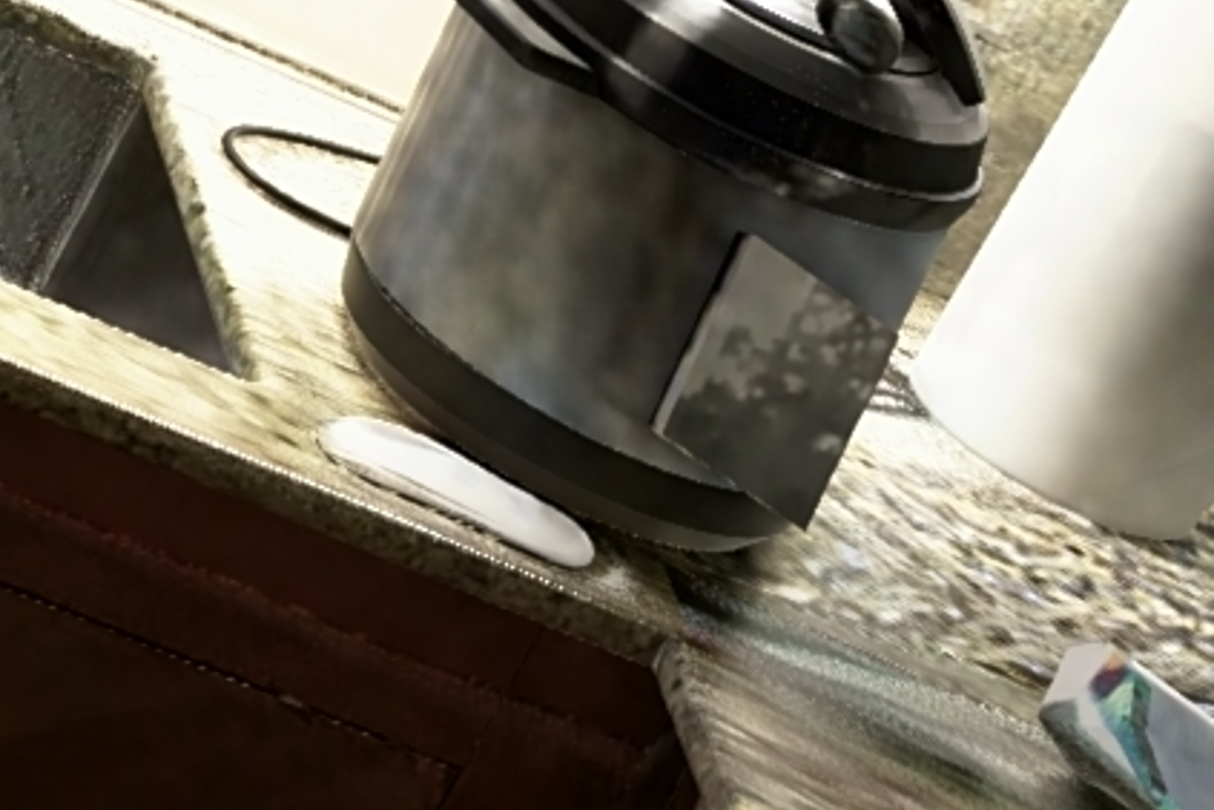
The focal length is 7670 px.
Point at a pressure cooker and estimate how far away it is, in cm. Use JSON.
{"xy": [584, 150], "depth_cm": 338.0}
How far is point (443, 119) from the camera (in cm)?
344.2
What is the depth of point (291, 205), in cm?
363.2
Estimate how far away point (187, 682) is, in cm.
337.7
